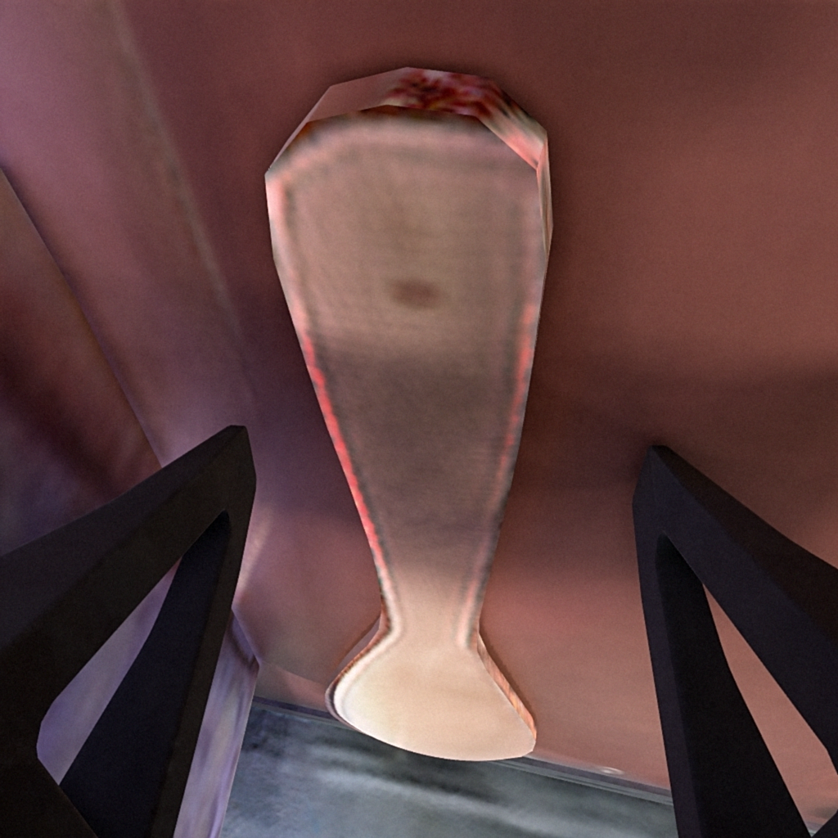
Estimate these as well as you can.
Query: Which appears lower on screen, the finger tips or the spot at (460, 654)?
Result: The spot at (460, 654).
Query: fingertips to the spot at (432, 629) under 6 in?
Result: Yes.
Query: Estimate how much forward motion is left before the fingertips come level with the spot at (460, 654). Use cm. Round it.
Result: Around 2 cm.
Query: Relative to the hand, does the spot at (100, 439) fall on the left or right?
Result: Left.
